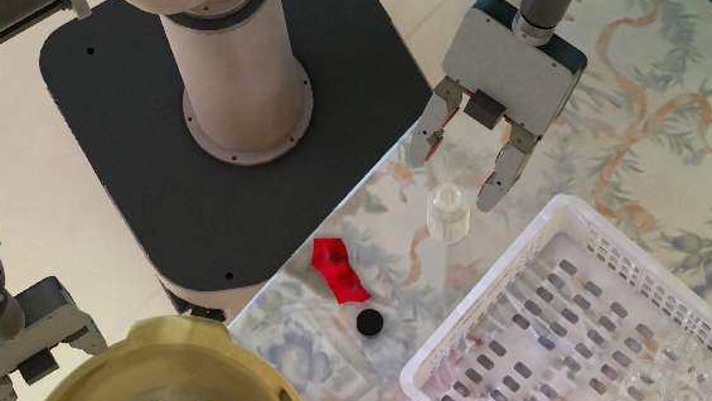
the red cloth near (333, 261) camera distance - 3.29 metres
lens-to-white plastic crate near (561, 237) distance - 3.30 metres
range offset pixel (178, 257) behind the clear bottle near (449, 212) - 0.59 metres
